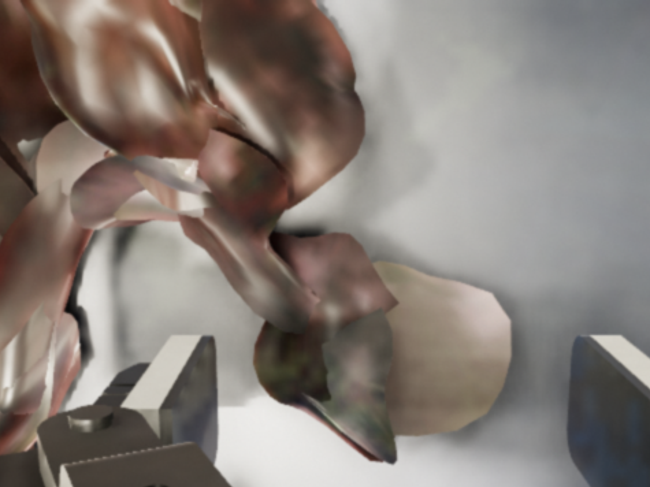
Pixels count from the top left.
vertical offset, wrist-cam image, gripper line to point column 569, row 81
(Unit: m)
Answer: up: 0.052 meters
which direction should the robot hand go, and how much, to face point column 372, row 43 straight on
(Unit: m)
Answer: left: 0.003 meters, up: 0.058 meters
left or right of the gripper, point column 569, row 81?
Answer: right
What forward advance puts the fingertips level with point column 372, row 43? (Unit: m)
Answer: 0.018 meters
